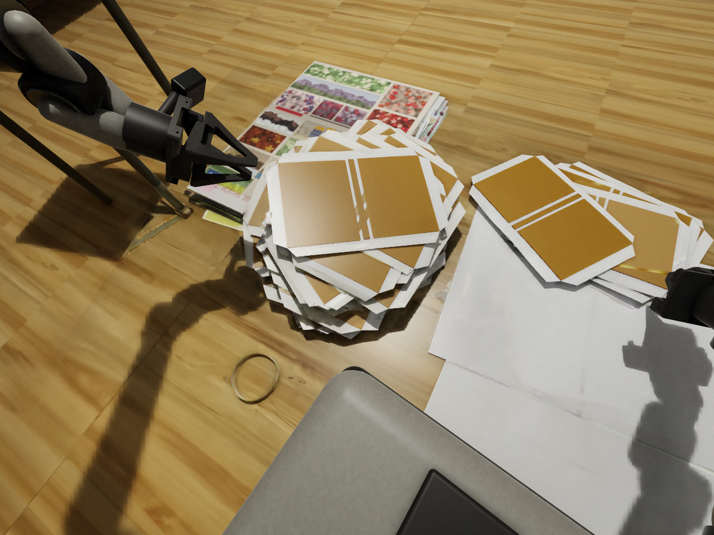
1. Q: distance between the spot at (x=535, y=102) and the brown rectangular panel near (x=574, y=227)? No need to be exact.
~15 inches
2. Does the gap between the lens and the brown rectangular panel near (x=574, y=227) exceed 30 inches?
No
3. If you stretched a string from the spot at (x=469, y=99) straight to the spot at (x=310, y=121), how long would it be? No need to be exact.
~16 inches
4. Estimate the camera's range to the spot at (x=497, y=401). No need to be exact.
~19 inches
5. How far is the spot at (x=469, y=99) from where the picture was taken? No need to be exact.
~31 inches
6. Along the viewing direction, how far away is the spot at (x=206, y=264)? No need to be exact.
~26 inches
